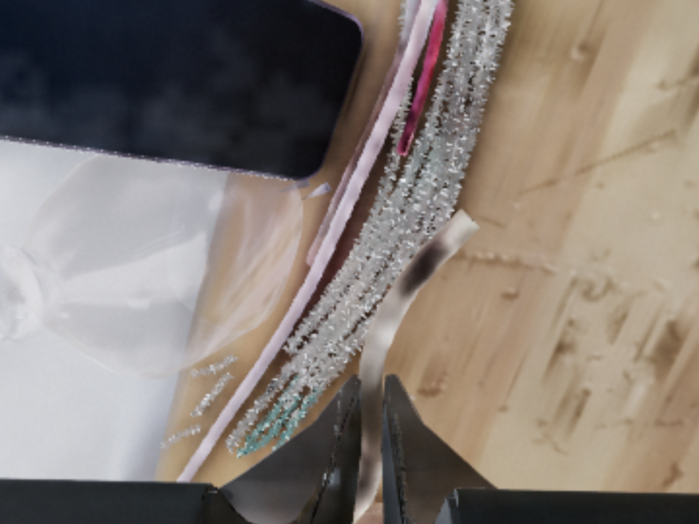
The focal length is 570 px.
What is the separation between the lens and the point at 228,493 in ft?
0.246

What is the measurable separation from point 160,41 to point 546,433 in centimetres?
21.0

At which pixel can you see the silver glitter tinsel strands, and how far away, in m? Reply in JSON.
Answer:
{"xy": [334, 325], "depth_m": 0.255}

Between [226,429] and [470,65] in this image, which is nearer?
[470,65]

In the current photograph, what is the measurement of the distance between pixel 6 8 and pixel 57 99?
0.027 meters

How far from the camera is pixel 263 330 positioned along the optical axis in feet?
0.949

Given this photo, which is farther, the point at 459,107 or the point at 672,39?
the point at 459,107

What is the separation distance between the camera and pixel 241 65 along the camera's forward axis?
207mm

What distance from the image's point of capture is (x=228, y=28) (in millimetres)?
198

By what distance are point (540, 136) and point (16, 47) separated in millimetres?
176

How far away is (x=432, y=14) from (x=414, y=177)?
0.066m

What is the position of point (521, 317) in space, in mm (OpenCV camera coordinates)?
(72, 23, 232)

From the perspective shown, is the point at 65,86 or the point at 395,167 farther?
the point at 395,167

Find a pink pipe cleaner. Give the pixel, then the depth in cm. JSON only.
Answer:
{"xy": [325, 253], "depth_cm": 25.6}

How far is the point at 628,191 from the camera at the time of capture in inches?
8.08

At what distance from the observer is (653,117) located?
197mm

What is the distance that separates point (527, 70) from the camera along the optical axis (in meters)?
0.212

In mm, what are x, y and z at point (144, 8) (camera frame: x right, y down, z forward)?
(-63, -79, 180)

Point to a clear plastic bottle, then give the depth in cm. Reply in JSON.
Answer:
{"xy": [197, 266], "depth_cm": 21.0}

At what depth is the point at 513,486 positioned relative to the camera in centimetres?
24.8
